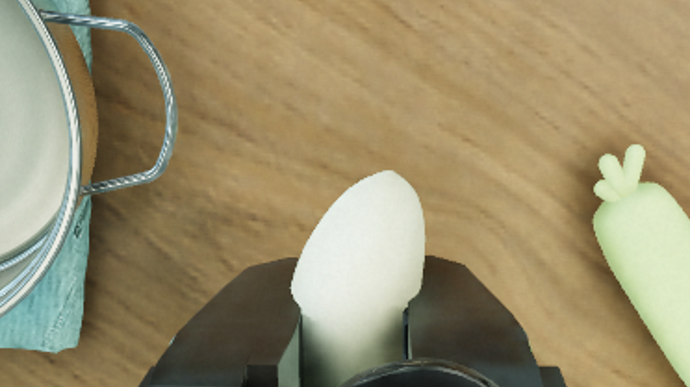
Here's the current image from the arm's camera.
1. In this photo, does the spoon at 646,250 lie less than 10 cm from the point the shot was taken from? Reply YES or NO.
NO
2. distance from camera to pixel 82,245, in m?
0.217 m
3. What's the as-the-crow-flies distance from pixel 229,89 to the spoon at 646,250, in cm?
10.7 cm
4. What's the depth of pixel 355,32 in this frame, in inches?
8.1 in
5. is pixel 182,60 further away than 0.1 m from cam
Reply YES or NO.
YES
